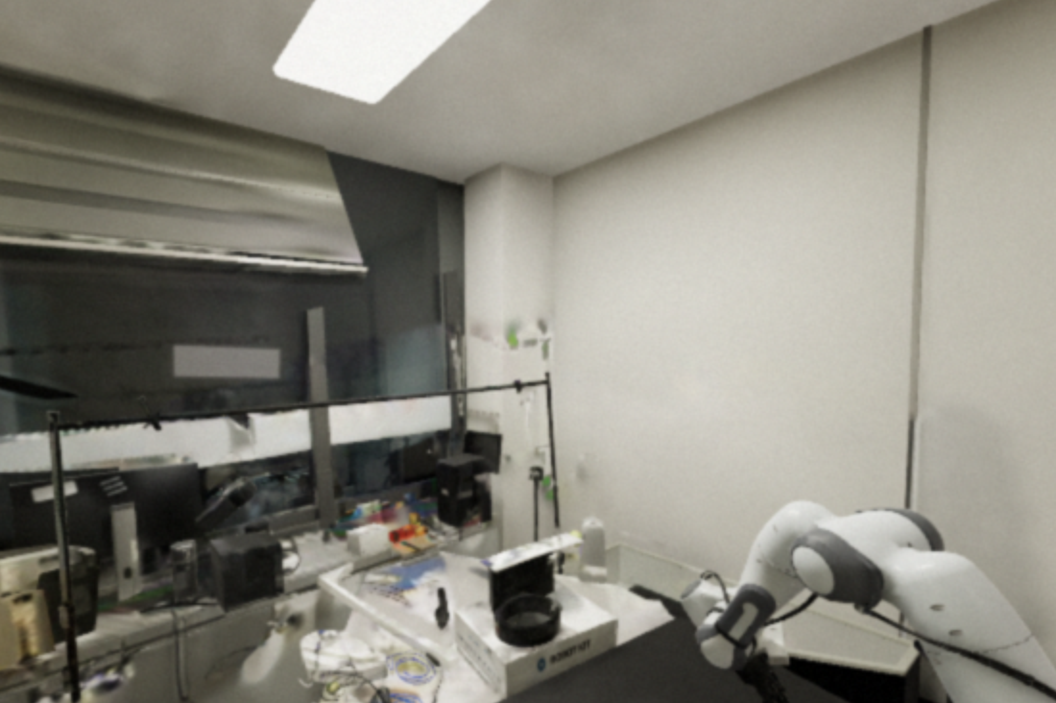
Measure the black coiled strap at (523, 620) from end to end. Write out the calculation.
True span ~ 20.1 cm
Opposite edges: (493, 620), (560, 620)
Span in pixels = 560 - 493 = 67 px
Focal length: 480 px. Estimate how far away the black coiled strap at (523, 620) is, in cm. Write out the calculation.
Depth = focal length * true span / span in pixels = 480 * 20.1 / 67 = 144.0 cm
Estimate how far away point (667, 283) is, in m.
2.456
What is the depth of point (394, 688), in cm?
137.5
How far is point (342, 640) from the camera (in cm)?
154.1
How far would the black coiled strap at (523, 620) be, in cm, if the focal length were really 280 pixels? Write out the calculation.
Depth = focal length * true span / span in pixels = 280 * 20.1 / 67 = 84.0 cm
